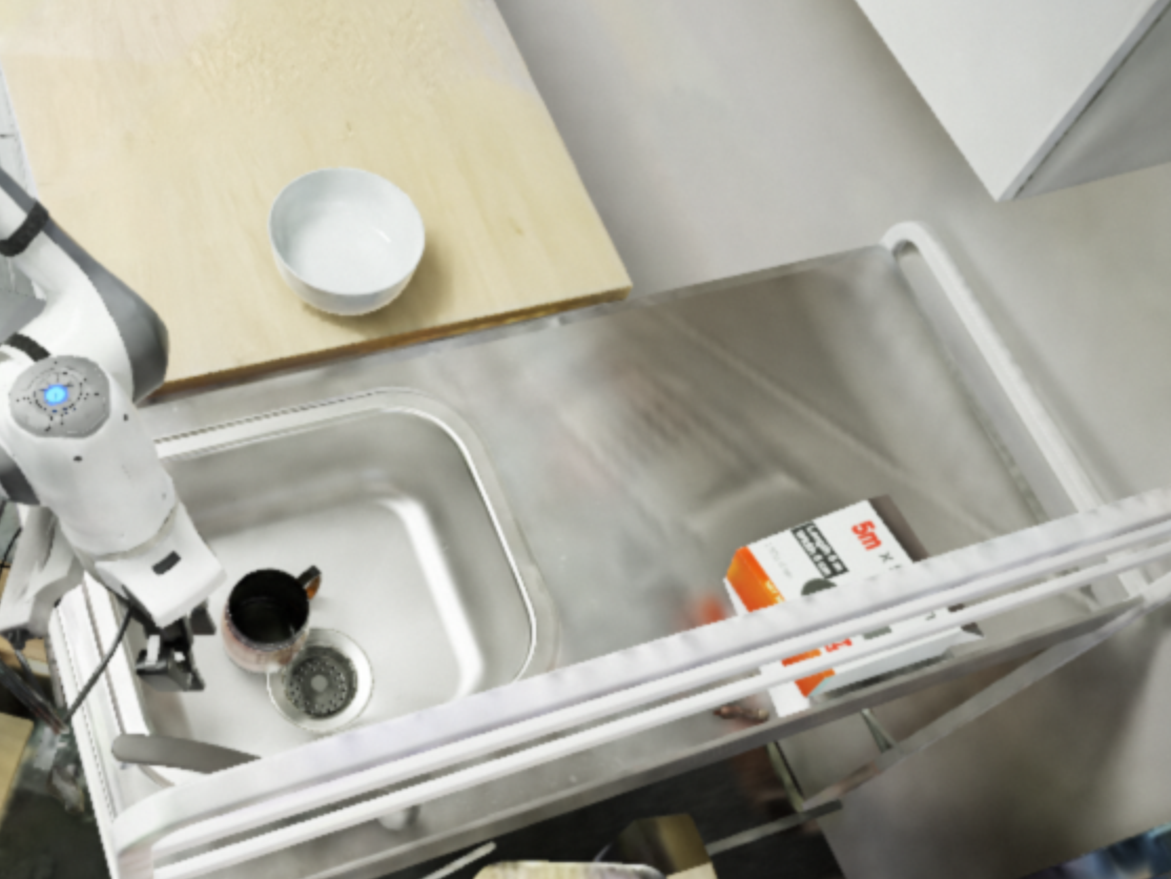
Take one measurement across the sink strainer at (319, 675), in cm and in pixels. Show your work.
Actual span ≈ 7.9 cm
Edges: (319, 645), (319, 716)
Apparent span = 716 - 645 = 71 px
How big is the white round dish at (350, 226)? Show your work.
Actual span ≈ 17.3 cm
Edges: (271, 241), (424, 241)
Apparent span = 424 - 271 = 153 px
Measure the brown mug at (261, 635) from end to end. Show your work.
Actual span ≈ 11.6 cm
Edges: (252, 673), (278, 570)
Apparent span = sqrt((278 - 252)^2 + (673 - 570)^2) = 106 px
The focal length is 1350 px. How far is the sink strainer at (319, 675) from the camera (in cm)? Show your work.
Depth = focal length * actual span / apparent span = 1350 * 7.9 / 71 = 150.2 cm
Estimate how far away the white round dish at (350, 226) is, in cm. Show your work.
Depth = focal length * actual span / apparent span = 1350 * 17.3 / 153 = 152.6 cm
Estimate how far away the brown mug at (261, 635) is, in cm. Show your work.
Depth = focal length * actual span / apparent span = 1350 * 11.6 / 106 = 147.7 cm
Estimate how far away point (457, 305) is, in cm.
157.4
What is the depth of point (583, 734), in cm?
104.5
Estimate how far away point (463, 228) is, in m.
1.630
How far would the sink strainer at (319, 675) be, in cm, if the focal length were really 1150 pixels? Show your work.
Depth = focal length * actual span / apparent span = 1150 * 7.9 / 71 = 128.0 cm
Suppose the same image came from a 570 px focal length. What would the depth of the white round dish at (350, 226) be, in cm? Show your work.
Depth = focal length * actual span / apparent span = 570 * 17.3 / 153 = 64.5 cm
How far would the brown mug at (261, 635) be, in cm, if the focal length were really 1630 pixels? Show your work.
Depth = focal length * actual span / apparent span = 1630 * 11.6 / 106 = 178.4 cm
